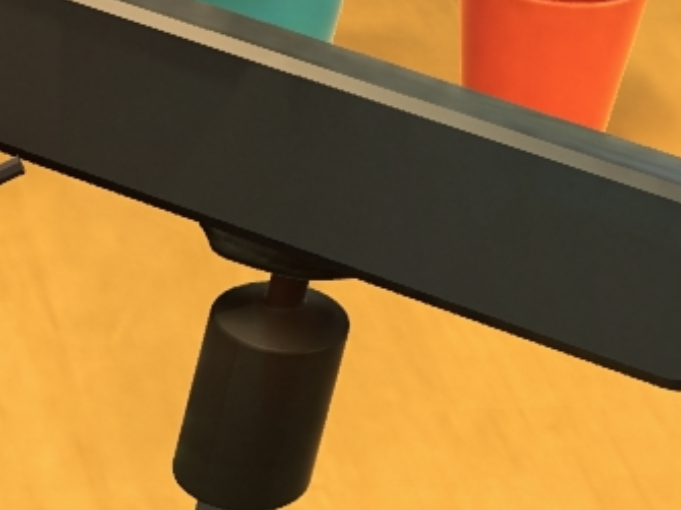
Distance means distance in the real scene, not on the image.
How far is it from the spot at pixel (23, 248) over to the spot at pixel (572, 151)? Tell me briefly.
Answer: The distance is about 32.9 in.
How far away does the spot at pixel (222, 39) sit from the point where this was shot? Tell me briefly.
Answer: The camera is 21.6 in from the spot at pixel (222, 39).
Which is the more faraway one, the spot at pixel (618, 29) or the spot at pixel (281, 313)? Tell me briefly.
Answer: That would be the spot at pixel (618, 29).
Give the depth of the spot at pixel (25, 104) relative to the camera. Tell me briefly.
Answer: Estimated at 22.2 in.
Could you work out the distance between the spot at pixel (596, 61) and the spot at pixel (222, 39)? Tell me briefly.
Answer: Roughly 34.3 in.
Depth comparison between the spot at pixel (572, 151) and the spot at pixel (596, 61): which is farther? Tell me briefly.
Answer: The spot at pixel (596, 61) is farther.
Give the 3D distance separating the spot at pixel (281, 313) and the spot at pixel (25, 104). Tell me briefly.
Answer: Approximately 2.1 in.
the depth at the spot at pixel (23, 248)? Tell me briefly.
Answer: Estimated at 53.0 in.
